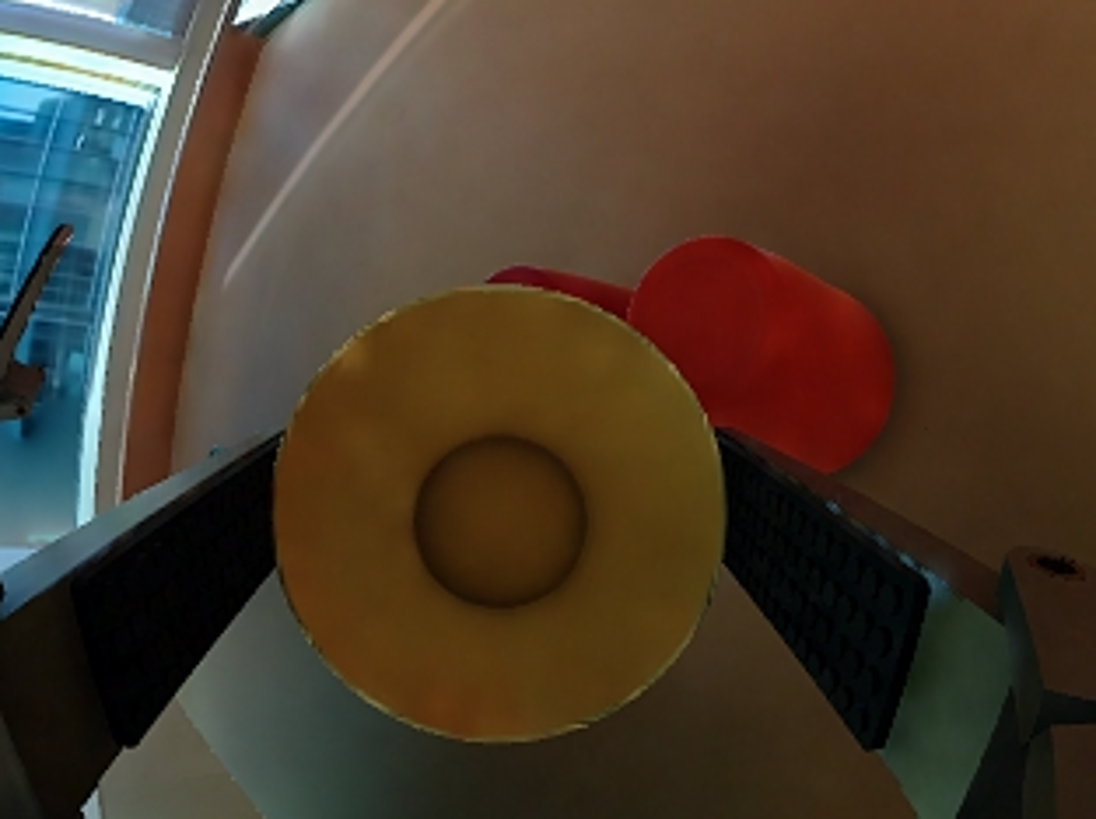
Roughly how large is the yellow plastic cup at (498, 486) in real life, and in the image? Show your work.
Physical size: about 7.9 cm
Edge pixels: (498, 284), (498, 741)
Size in the image = 741 - 284 = 457 px
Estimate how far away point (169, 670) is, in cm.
6.8
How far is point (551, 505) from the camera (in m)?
0.187
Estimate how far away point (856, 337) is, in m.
0.181
